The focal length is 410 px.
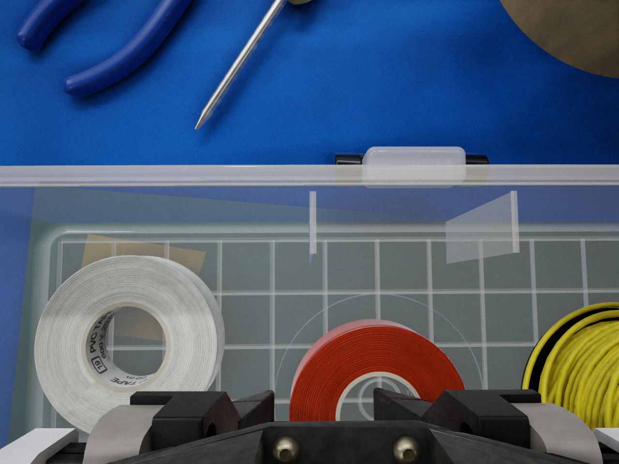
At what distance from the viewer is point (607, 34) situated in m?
0.135

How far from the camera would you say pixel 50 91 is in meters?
0.196

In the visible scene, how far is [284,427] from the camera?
0.072 m

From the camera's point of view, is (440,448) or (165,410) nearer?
(440,448)

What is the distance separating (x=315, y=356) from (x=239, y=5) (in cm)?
16.8

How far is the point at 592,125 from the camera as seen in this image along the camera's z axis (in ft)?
0.654

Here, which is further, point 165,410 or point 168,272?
point 168,272

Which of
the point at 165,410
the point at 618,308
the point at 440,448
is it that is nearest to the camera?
the point at 440,448

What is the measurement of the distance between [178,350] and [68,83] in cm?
12.8

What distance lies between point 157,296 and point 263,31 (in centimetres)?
12.6

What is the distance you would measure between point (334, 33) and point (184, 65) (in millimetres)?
74

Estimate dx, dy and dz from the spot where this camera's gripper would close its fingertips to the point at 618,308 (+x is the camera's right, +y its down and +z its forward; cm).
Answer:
(13.3, -4.2, 1.1)

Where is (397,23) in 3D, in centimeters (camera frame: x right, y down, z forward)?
(4.3, -10.2, 20.1)

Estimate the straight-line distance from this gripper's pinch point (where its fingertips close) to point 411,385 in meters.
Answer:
0.039

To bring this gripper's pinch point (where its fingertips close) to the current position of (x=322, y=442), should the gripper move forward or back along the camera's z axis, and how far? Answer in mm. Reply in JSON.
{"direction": "back", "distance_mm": 103}

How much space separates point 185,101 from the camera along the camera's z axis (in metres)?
0.196

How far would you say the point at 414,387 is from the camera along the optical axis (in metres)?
0.165

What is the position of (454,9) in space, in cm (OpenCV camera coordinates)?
(7.1, -10.9, 20.2)

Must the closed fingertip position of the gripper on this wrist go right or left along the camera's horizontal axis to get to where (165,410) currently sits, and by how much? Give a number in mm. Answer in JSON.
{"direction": "left", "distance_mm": 39}

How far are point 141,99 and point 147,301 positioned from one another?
0.097 m

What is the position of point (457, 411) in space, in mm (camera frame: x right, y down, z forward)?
(35, 43, 99)

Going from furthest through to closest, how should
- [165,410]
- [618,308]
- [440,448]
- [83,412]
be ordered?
[618,308]
[83,412]
[165,410]
[440,448]

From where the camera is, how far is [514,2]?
0.494 ft

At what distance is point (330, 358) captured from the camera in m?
0.165

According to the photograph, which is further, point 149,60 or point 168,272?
point 149,60

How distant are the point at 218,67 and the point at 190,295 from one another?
109 mm

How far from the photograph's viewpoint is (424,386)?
0.165 metres
